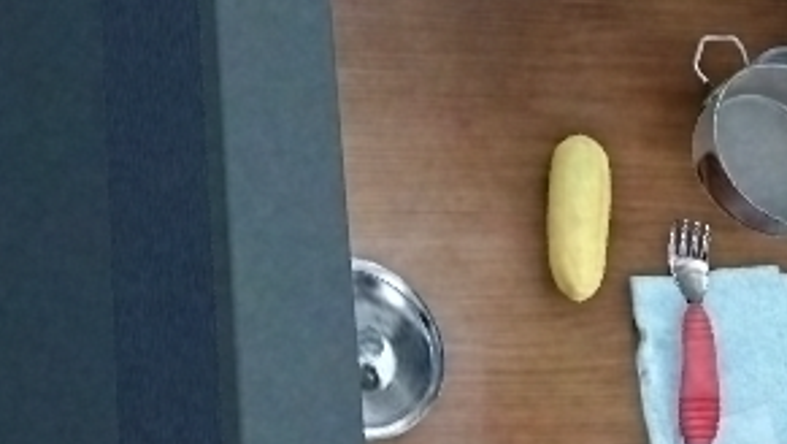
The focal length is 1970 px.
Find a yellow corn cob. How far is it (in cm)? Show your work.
Position in the image: (569, 239)
Edge pixels: (573, 299), (583, 135)
Apparent span = √((583 − 573)² + (299 − 135)²) = 164 px
True span ≈ 9.0 cm
Distance from the camera = focal length × true span / apparent span = 1970 × 9.0 / 164 = 108.1 cm
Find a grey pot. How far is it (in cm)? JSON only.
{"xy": [764, 128], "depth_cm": 103.6}
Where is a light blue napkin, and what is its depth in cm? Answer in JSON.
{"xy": [761, 426], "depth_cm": 107.1}
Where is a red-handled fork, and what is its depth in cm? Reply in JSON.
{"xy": [704, 380], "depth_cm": 104.6}
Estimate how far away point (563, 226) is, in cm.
104.1
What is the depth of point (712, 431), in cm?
104.2
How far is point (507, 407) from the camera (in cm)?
102.1
